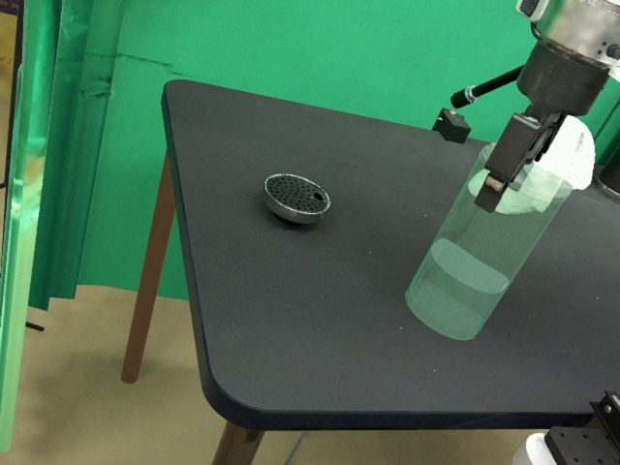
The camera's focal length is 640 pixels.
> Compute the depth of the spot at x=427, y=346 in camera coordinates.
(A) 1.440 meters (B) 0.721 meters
(B)
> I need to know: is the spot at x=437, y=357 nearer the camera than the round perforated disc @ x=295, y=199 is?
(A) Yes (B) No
(A)
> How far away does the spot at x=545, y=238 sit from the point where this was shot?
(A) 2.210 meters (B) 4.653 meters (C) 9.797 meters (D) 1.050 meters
(D)
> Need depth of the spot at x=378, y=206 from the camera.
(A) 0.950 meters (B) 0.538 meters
(A)
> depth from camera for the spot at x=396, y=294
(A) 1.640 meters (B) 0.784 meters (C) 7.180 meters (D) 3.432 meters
(B)
